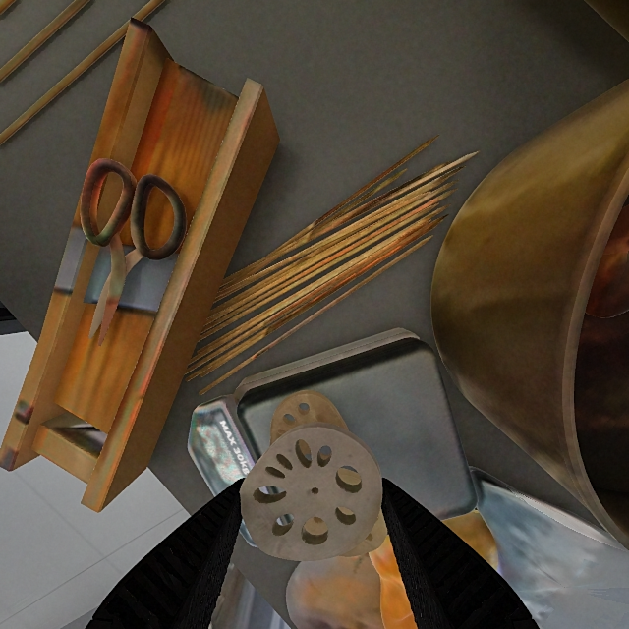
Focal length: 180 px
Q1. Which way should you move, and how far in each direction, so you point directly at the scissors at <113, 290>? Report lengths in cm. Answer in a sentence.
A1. Shift 13.3 cm left and 10.7 cm up.

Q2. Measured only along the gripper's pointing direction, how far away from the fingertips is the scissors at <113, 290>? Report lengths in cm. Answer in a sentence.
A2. I'd say 2.5 cm.

